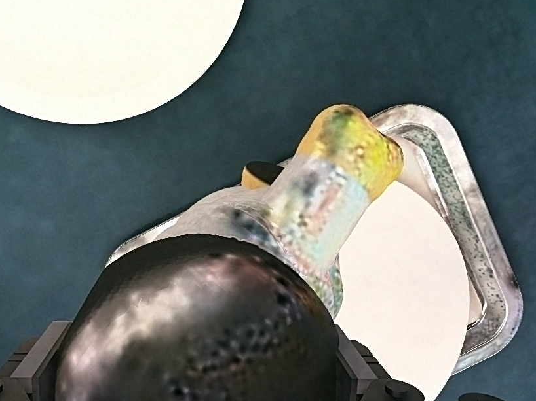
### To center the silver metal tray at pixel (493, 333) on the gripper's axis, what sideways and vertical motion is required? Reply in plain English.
In the gripper frame, pointing the fingers straight at the silver metal tray at pixel (493, 333) calls for a shift of 21.0 centimetres to the right and 7.1 centimetres down.

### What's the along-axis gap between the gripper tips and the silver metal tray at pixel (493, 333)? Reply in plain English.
Moving straight along its axis, the tool tip reaches the level of the silver metal tray at pixel (493, 333) after 15.9 centimetres.

